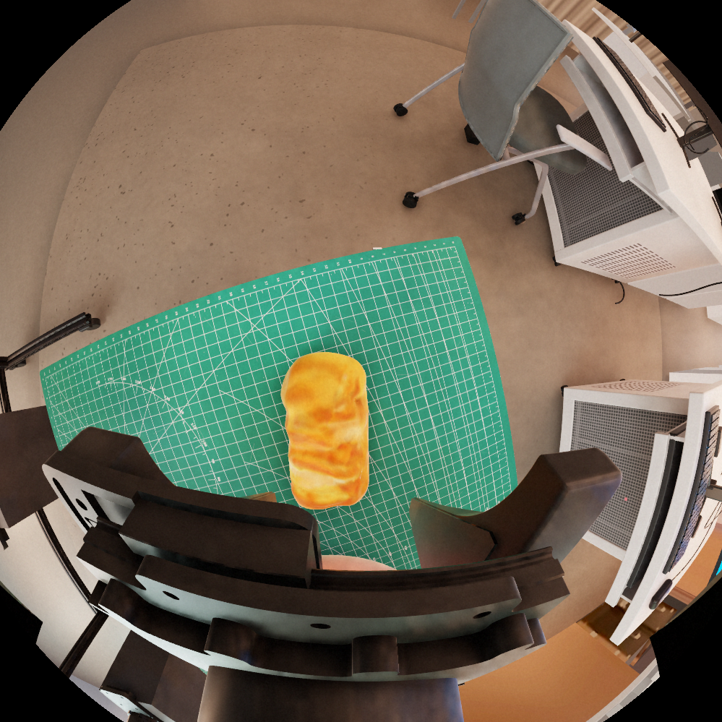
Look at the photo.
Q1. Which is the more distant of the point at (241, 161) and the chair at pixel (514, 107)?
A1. It's the point at (241, 161).

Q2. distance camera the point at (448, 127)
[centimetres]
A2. 105.5 centimetres or so.

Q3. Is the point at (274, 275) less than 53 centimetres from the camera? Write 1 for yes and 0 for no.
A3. 1

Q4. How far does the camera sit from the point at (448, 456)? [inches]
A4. The depth is 9.8 inches.

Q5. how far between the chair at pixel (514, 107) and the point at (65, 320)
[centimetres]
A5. Straight line: 165.5 centimetres.

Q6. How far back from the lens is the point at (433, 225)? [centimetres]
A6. I'd estimate 103.0 centimetres.

